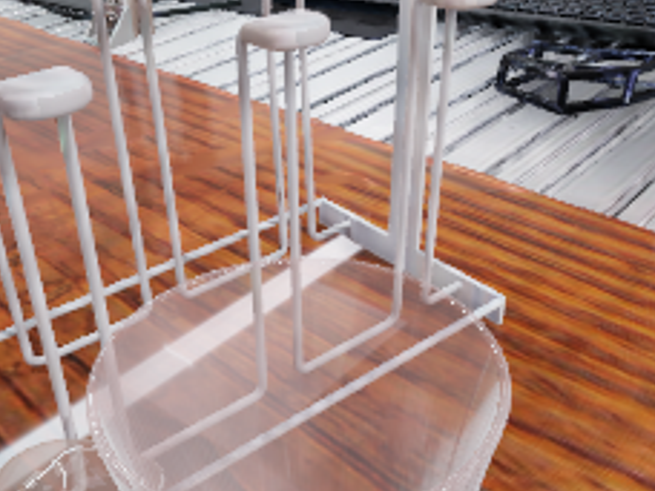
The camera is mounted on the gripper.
Q1. What depth does the camera see the clear cup at (366, 443) at? Answer in a sentence.
A1. The estimated depth of the clear cup at (366, 443) from the camera is 22.2 centimetres.

Q2. How far away from the viewer does the black keyboard at (518, 7) sit? Answer in a sentence.
A2. From where the picture was taken, the black keyboard at (518, 7) is about 77.3 centimetres away.

Q3. Which sits in front relative to the camera, the point at (420, 136) or the point at (564, 170)? Answer in a sentence.
A3. Between the point at (420, 136) and the point at (564, 170), the one more in the foreground is the point at (420, 136).

Q4. What's the camera-distance offset of the point at (211, 176) beyond the point at (550, 308)? Answer in a sentence.
A4. From the viewpoint, the point at (211, 176) is farther than the point at (550, 308) by approximately 12.5 centimetres.

Q5. Estimate, in the real 3D scene, the distance from the black keyboard at (518, 7) to the point at (211, 176). Answer in a sentence.
A5. In the real scene, the black keyboard at (518, 7) and the point at (211, 176) are separated by 38.0 centimetres, point to point.

Q6. Find which of the point at (127, 294) and the point at (317, 21) lies farther from the camera. Answer in a sentence.
A6. Of the point at (127, 294) and the point at (317, 21), the more distant from the viewpoint is the point at (127, 294).

Q7. Is the point at (610, 414) less than 60 centimetres from the camera?
A7. Yep.

Q8. How far is the point at (550, 308) away from the clear cup at (366, 443)? Answer in a sentence.
A8. The point at (550, 308) and the clear cup at (366, 443) sit about 21.3 centimetres from each other.

